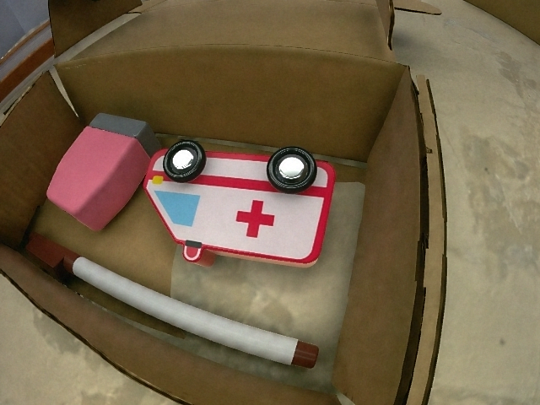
The estimated distance from the toy ambulance at x=269, y=221 to the pink block at x=110, y=180 is 2.7 inches.
The 3D distance between the surface at x=255, y=40 and the surface at x=356, y=163 comes to 2.7 inches.
Seen from the camera, the toy ambulance at x=269, y=221 lies at a depth of 3.5 inches.
The pink block at x=110, y=180 sits 4.1 inches from the camera.
The vector from the surface at x=37, y=171 to the surface at x=170, y=116 has a length of 3.4 inches.
